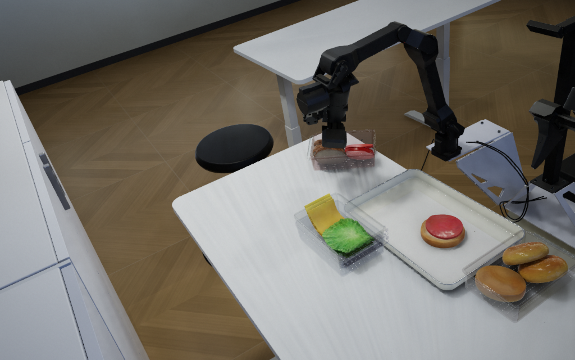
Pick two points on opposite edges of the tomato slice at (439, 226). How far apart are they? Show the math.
Real span: about 8.4 cm
Opposite edges: (425, 226), (463, 226)
Span in the image = 463 - 425 = 38 px
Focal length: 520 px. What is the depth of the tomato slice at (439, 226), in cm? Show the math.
Distance = focal length * real span / span in the image = 520 * 8.4 / 38 = 114.9 cm
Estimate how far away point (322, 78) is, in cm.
122.9
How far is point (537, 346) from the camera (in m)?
0.947
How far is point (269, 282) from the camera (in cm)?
118.8
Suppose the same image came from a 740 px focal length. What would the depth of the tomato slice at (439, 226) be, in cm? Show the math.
Distance = focal length * real span / span in the image = 740 * 8.4 / 38 = 163.6 cm
